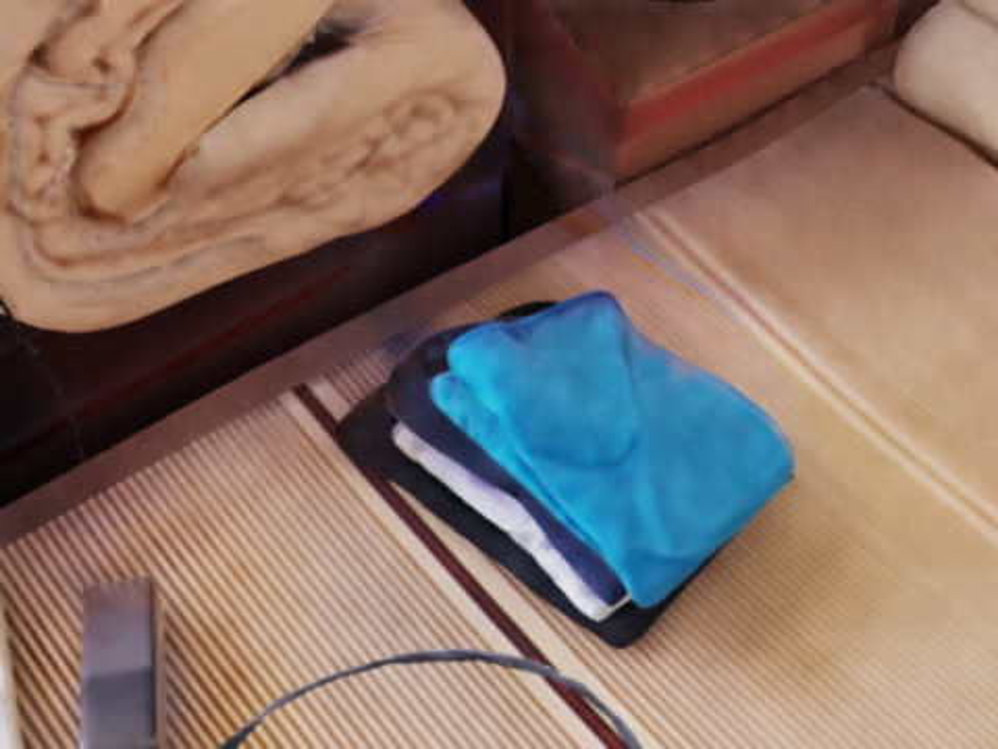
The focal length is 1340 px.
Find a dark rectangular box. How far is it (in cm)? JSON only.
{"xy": [115, 612], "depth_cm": 97.6}
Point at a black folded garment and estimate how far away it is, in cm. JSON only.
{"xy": [364, 440], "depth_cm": 112.6}
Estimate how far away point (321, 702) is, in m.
0.994
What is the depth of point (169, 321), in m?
1.233
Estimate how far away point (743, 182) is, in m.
1.414
